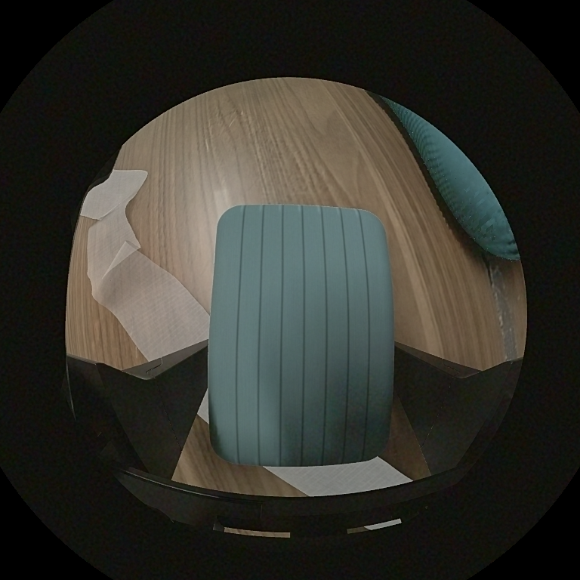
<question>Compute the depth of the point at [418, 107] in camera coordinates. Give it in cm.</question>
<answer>1.1 centimetres</answer>
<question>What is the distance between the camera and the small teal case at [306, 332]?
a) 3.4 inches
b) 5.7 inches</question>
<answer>a</answer>
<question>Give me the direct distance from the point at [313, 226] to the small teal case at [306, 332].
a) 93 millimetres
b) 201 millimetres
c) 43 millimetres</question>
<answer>c</answer>
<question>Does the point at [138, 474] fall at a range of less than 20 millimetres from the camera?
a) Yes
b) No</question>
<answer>b</answer>
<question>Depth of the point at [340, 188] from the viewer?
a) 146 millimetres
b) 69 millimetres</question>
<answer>a</answer>
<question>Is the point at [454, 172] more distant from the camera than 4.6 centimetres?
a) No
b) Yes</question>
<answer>b</answer>
